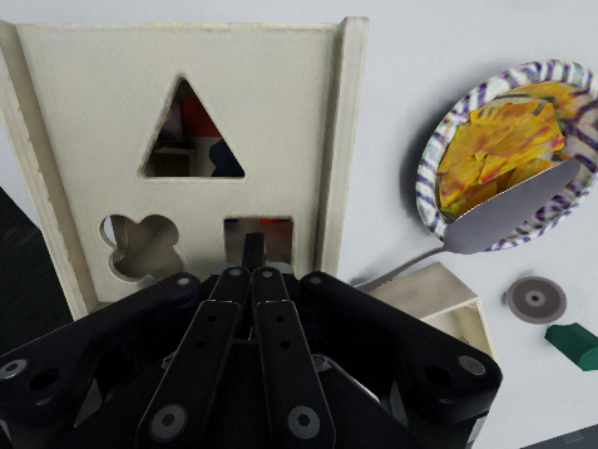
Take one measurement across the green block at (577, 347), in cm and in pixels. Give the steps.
Real span ≈ 3.9 cm
Edge pixels: (569, 359), (589, 331)
Apparent span = √((589 − 569)² + (359 − 331)²) = 34 px
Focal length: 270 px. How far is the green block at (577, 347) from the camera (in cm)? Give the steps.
Depth = focal length × real span ÷ apparent span = 270 × 3.9 ÷ 34 = 31.0 cm
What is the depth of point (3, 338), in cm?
135.3
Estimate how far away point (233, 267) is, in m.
0.107
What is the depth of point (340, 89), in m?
0.102
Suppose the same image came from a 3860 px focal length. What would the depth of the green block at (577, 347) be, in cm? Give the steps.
Depth = focal length × real span ÷ apparent span = 3860 × 3.9 ÷ 34 = 442.8 cm
